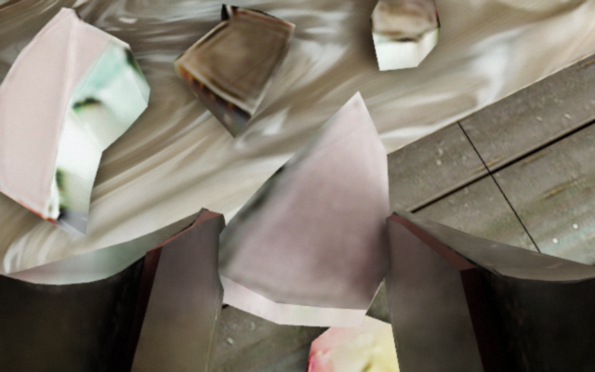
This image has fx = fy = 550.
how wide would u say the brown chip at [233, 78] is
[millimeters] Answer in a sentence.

That'd be about 40 mm.

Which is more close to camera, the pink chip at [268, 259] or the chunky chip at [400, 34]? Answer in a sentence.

I'd say the pink chip.

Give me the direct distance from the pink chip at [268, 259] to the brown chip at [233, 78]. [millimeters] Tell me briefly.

Approximately 82 mm.

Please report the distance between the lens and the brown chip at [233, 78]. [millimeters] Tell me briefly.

Looks like 182 mm.

